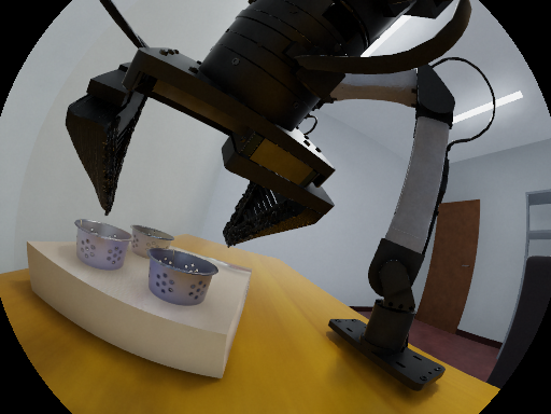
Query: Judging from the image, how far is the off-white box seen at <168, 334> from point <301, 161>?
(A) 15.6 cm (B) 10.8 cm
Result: A
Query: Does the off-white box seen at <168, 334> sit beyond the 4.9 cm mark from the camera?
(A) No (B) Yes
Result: B
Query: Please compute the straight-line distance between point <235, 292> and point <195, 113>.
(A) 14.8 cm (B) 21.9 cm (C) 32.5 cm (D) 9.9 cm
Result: B
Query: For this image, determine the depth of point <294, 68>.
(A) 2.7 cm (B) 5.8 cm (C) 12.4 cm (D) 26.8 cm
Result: B
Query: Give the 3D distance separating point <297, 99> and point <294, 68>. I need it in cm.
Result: 1.4 cm
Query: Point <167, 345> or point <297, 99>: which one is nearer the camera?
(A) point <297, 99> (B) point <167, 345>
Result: A
